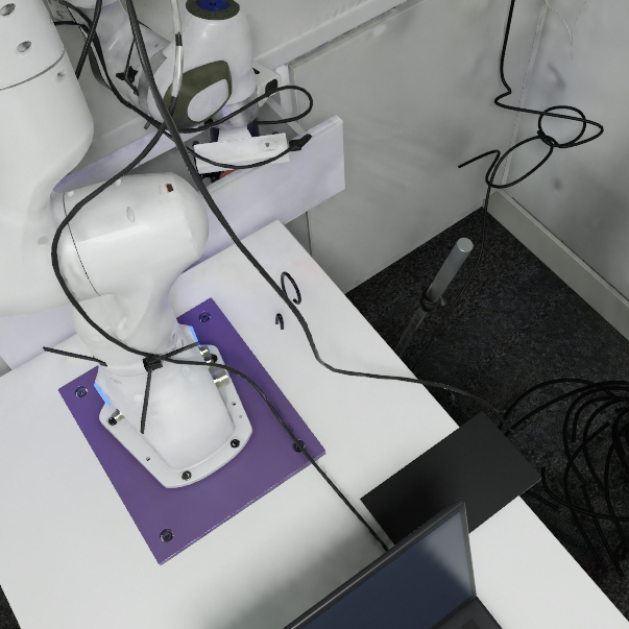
<question>What distance is there between point (23, 308) and point (253, 468)? [centimeters]</question>
<answer>Approximately 37.8 centimeters</answer>
<question>What distance is there between point (567, 406) and point (433, 64)? [centimeters]</question>
<answer>Approximately 87.1 centimeters</answer>
<question>What distance is there between point (274, 95) and point (29, 490)? [centimeters]</question>
<answer>Approximately 74.0 centimeters</answer>
<question>Verify: point (29, 490) has smaller depth from the camera than point (274, 95). Yes or no?</question>
<answer>Yes</answer>
<question>camera distance: point (23, 308) less than point (433, 64)? Yes or no?</question>
<answer>Yes</answer>
<question>Quick one: depth of point (139, 519)? [centimeters]</question>
<answer>Approximately 97.8 centimeters</answer>
<question>Looking at this photo, what's the depth of point (567, 406)? [centimeters]</question>
<answer>Approximately 180.4 centimeters</answer>
<question>What distance is point (253, 468) from the camera at? [centimeters]</question>
<answer>Approximately 100.1 centimeters</answer>
